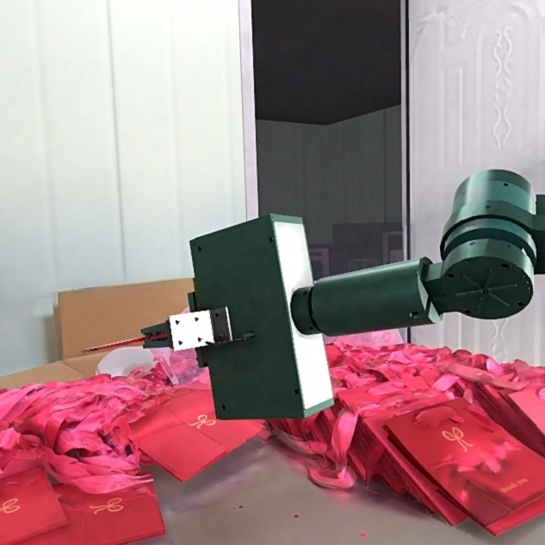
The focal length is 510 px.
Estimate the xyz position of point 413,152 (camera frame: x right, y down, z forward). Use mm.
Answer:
(582, -493, 2114)

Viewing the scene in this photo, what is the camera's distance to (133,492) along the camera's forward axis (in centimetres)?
54.8

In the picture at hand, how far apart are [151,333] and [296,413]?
0.567 feet

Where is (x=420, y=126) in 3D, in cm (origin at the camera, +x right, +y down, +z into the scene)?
(59.8, -59.0, 206.9)

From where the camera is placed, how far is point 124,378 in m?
0.779

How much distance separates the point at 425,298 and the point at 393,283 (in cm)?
2.1

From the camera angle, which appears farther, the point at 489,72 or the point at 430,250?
the point at 430,250

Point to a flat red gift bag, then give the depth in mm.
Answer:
(21, 511), 509 mm

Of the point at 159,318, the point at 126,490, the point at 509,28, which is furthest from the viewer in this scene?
the point at 509,28

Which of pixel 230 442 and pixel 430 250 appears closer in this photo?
pixel 230 442

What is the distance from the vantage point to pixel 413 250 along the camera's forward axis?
7.080 feet

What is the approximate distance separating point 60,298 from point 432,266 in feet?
3.811

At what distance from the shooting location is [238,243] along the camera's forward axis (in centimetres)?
39.5

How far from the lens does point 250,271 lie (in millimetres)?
389

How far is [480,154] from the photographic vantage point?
1.822 m

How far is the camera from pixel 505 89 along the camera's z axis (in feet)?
5.623

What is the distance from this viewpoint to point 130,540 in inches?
18.37

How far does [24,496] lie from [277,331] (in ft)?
1.200
